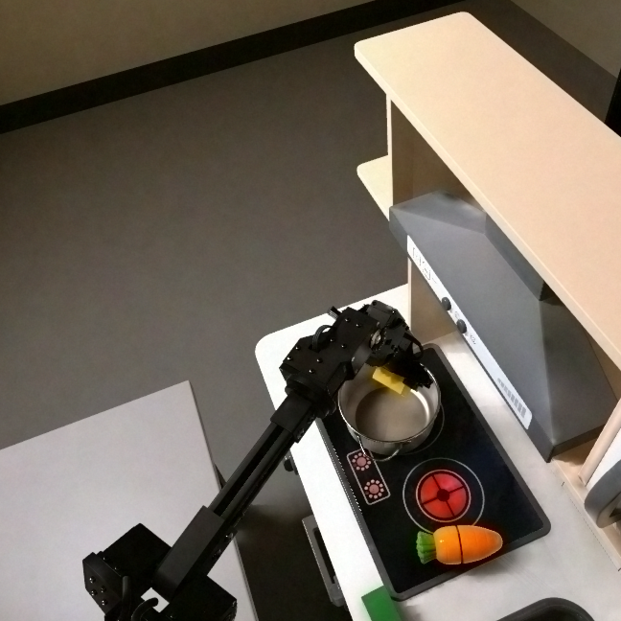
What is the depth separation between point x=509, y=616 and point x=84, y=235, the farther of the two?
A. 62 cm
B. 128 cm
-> B
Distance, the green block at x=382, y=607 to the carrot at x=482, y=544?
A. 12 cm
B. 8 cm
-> A
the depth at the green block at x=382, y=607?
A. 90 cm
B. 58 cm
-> B
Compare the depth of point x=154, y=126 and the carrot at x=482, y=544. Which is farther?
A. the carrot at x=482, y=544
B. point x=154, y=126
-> B
